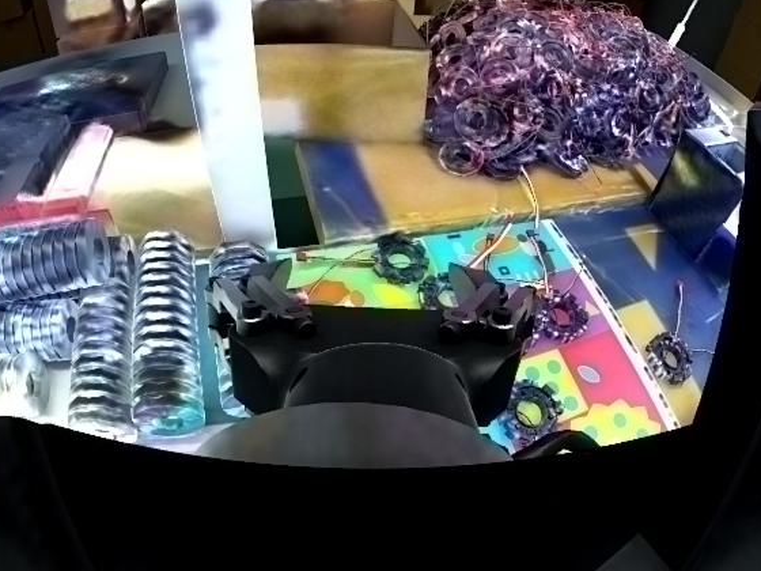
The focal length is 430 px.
tool tip to the white post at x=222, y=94, distance please
Round it. Tell me briefly.
Close to 0.20 m.
offset fingertips→point x=8, y=329, gripper frame, all three axes
Round it. Tell me briefly.
You'd move 0.34 m left, 0.09 m down and 0.04 m forward.
How far must you still advance to be level with point x=512, y=76? Round it. Tell me briefly.
Point x=512, y=76: 0.33 m.
does the tool need to go right to center on point x=512, y=76
True or false?
True.
How far past the fingertips, in the pointing direction, is point x=234, y=89? Round it. Tell me briefly.
Something like 0.12 m.
how far sideways is point x=234, y=89 from the tool tip
Round it. Tell me briefly.
It comes to 0.11 m left.
Is moving up or moving down in the wrist cam view what aims the gripper at point x=512, y=76? Tell me briefly.
Looks like up.
